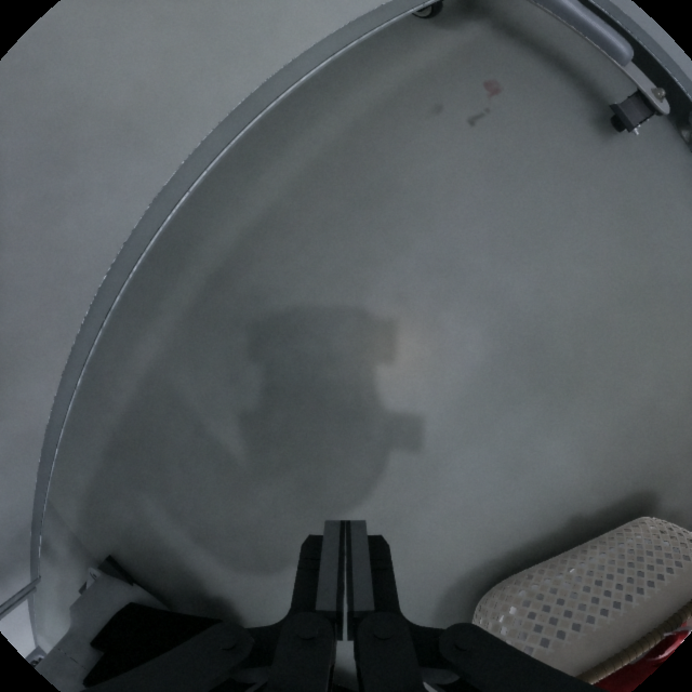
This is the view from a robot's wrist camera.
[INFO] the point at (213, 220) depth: 20 cm
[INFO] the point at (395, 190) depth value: 20 cm
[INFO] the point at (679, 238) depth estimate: 18 cm
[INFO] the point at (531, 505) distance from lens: 21 cm
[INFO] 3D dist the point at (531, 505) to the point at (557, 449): 5 cm
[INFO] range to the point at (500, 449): 20 cm
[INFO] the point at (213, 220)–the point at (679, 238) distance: 46 cm
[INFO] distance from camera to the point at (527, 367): 20 cm
